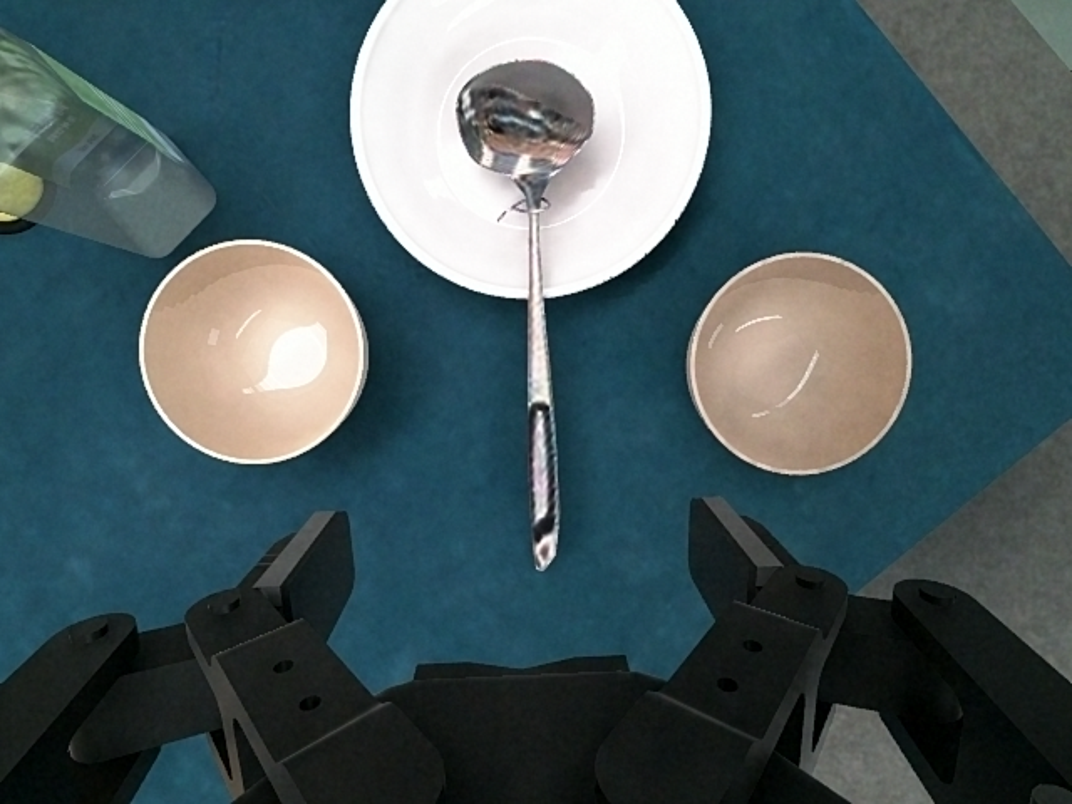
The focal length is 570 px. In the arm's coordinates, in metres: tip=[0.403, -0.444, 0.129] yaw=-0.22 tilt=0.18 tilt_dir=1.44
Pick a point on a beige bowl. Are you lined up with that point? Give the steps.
Beige bowl: at (808, 386)
Going straight down, the gripper lands at: (527, 438)
Error right in the picture ≈ 0.176 m
Error up in the picture ≈ 0.027 m
Picture right, in the arm's axes = (cos(yaw), sin(yaw)) = (cos(-0.22), sin(-0.22)) = (0.976, -0.218)
Picture up, in the arm's axes = (-sin(yaw), cos(yaw)) = (0.218, 0.976)
Move = error right × picture right + error up × picture up = 0.176 × (0.976, -0.218) + 0.027 × (0.218, 0.976) = (0.178, -0.012) m
Goal = tip + move = (0.403, -0.444) + (0.178, -0.012) = (0.581, -0.456) m
Length of the move = √(0.178² + (-0.012)²) = 0.178 m
Lined up (within 0.02 m)? 0.178 ≥ 0.02, so no
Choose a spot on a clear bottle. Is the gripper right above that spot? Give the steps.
Clear bottle: at (92, 180)
Going straight down, the gripper lands at: (527, 438)
Error right in the picture ≈ -0.198 m
Error up in the picture ≈ 0.139 m
Picture right, in the arm's axes = (cos(yaw), sin(yaw)) = (cos(-0.22), sin(-0.22)) = (0.976, -0.218)
Picture up, in the arm's axes = (-sin(yaw), cos(yaw)) = (0.218, 0.976)
Move = error right × picture right + error up × picture up = -0.198 × (0.976, -0.218) + 0.139 × (0.218, 0.976) = (-0.163, 0.179) m
Goal = tip + move = (0.403, -0.444) + (-0.163, 0.179) = (0.240, -0.265) m
Length of the move = √((-0.163)² + 0.179²) = 0.242 m
Lined up (within 0.02 m)? 0.242 ≥ 0.02, so no
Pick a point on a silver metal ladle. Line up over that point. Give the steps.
Silver metal ladle: at (518, 141)
Going straight down, the gripper lands at: (527, 438)
Error right in the picture ≈ 0.001 m
Error up in the picture ≈ 0.182 m
Picture right, in the arm's axes = (cos(yaw), sin(yaw)) = (cos(-0.22), sin(-0.22)) = (0.976, -0.218)
Picture up, in the arm's axes = (-sin(yaw), cos(yaw)) = (0.218, 0.976)
Move = error right × picture right + error up × picture up = 0.001 × (0.976, -0.218) + 0.182 × (0.218, 0.976) = (0.041, 0.177) m
Goal = tip + move = (0.403, -0.444) + (0.041, 0.177) = (0.444, -0.267) m
Length of the move = √(0.041² + 0.177²) = 0.182 m
Lined up to begin with (within 0.02 m)? 0.182 ≥ 0.02, so no
